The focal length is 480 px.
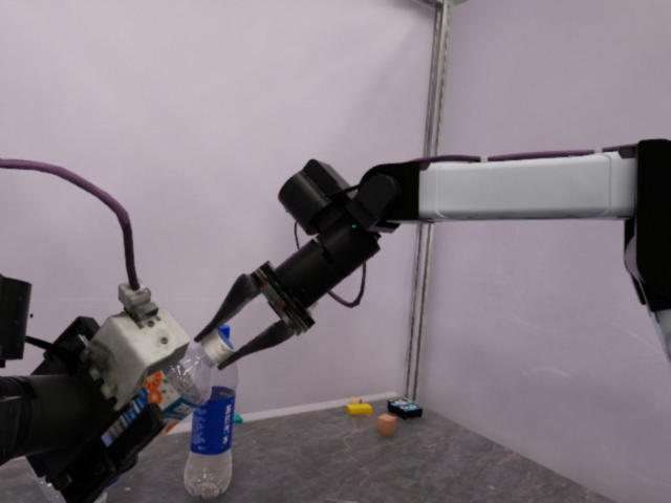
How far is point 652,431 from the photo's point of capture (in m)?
0.739

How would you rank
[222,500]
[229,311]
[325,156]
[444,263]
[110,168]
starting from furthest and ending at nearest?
[444,263] > [325,156] > [110,168] > [222,500] > [229,311]

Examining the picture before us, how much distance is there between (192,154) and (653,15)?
80.4 cm

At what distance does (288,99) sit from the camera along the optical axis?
0.960m

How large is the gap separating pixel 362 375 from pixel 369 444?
26.6cm

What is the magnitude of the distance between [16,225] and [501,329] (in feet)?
2.919

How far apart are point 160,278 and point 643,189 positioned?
2.425ft

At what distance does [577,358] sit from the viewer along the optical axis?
843 mm

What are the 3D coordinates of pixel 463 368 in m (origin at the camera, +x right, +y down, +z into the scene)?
(0.285, 0.259, 1.053)

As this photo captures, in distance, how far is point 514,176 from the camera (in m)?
0.430

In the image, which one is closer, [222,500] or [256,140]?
[222,500]

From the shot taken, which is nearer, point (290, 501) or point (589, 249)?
point (290, 501)

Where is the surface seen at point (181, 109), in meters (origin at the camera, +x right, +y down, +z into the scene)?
(-0.274, -0.254, 0.849)

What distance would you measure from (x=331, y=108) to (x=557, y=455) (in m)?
0.806

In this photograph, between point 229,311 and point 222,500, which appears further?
point 222,500

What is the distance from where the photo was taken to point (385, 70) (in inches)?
42.67

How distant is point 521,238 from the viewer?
3.106 feet

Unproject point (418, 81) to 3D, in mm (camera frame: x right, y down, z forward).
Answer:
(200, -409, 1140)

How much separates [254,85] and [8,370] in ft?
2.103

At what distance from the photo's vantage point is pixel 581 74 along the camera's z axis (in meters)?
0.859

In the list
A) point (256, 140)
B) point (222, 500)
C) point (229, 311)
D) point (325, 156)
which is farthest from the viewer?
point (325, 156)

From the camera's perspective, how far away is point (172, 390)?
0.439 meters

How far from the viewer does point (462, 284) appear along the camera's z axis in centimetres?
106.6
